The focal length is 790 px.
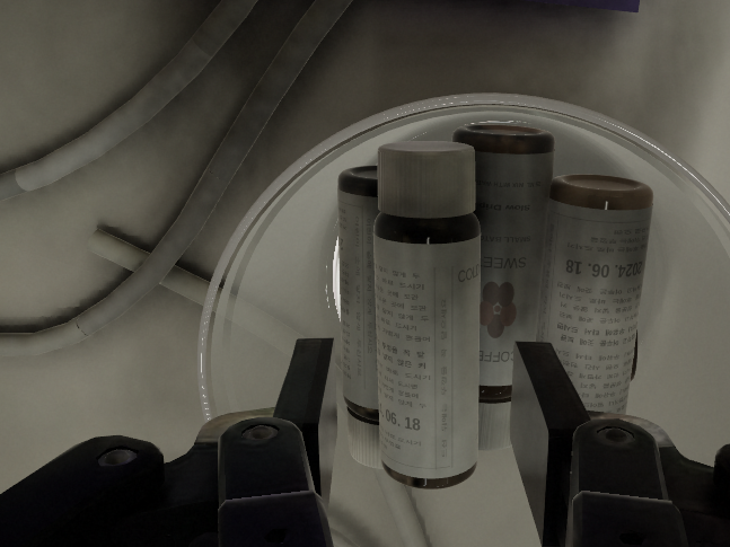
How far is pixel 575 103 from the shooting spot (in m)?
0.211

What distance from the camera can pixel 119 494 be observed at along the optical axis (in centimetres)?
10.0

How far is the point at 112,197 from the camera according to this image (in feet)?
0.804

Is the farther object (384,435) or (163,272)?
(163,272)

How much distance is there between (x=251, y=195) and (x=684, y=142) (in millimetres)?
123

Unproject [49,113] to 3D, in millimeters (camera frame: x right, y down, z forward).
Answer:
(-95, -48, 241)

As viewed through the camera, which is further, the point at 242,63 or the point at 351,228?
the point at 242,63

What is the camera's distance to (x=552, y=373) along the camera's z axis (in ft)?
0.449

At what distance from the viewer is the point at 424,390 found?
0.170 m

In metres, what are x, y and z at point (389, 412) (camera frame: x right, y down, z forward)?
(0.006, 0.031, 0.177)

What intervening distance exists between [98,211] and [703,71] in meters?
0.179

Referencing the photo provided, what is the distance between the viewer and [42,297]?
260 mm

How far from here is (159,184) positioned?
0.241 metres

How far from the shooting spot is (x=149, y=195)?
242mm

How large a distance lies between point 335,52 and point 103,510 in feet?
0.502

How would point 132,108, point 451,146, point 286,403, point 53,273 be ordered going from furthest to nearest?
point 53,273 → point 132,108 → point 451,146 → point 286,403

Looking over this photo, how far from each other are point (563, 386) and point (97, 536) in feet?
0.249
